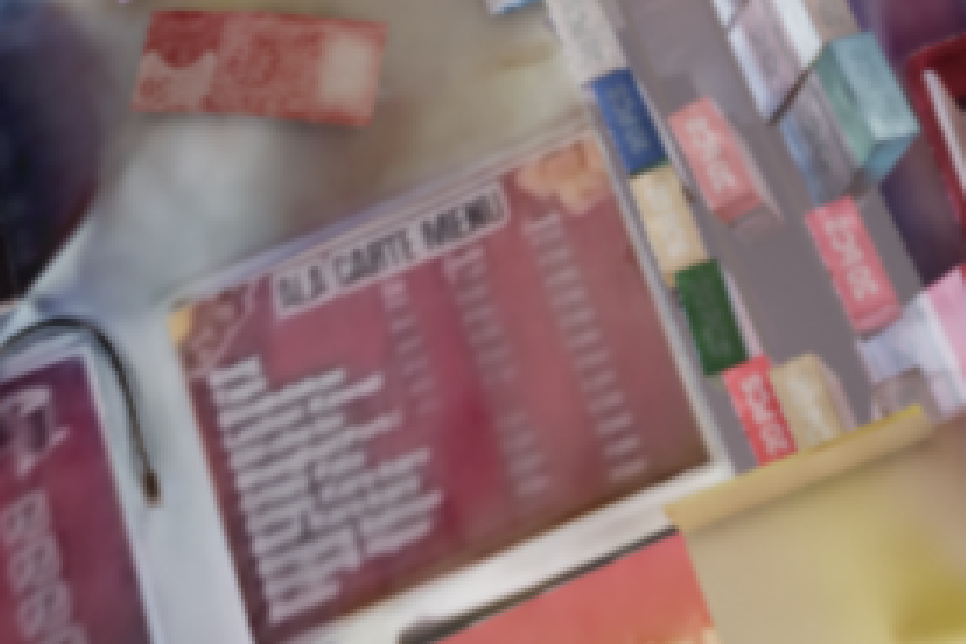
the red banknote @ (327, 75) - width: 65 millimeters
